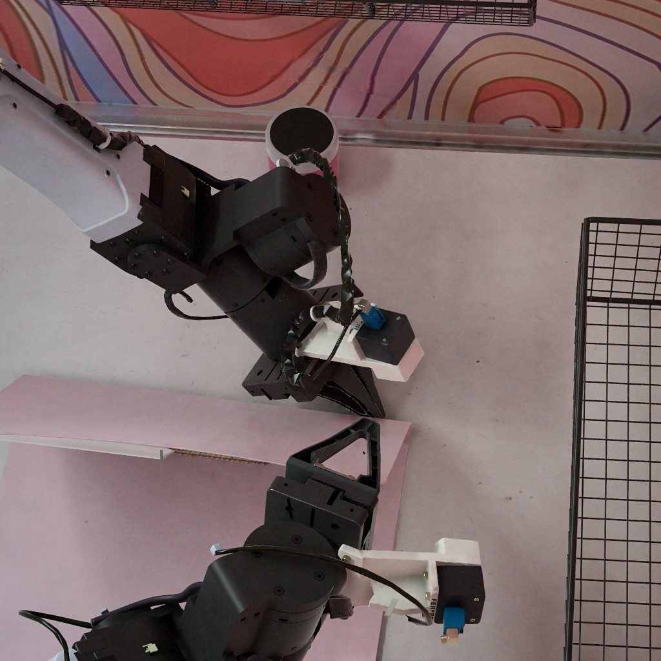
What's the camera's distance to the surface at (344, 150) in metres? A rough figure will do.
1.7 m from the camera.
Depth to the surface at (600, 172), please. Give it in metres. A rough figure will do.
It's about 1.7 m away.
At what distance from the camera does the surface at (273, 248) appear in metres? A rough figure will do.
Its depth is about 1.4 m.
Can you tell me whether the surface at (273, 444) or the surface at (660, 39) is closer to the camera?
The surface at (273, 444) sits closer.
What's the depth to the surface at (252, 348) in metres? A rough figure will do.
Roughly 1.6 m.
Give me the direct distance from the surface at (660, 39) to the surface at (423, 457). Give it in metres. A rough figure will do.
~0.4 m
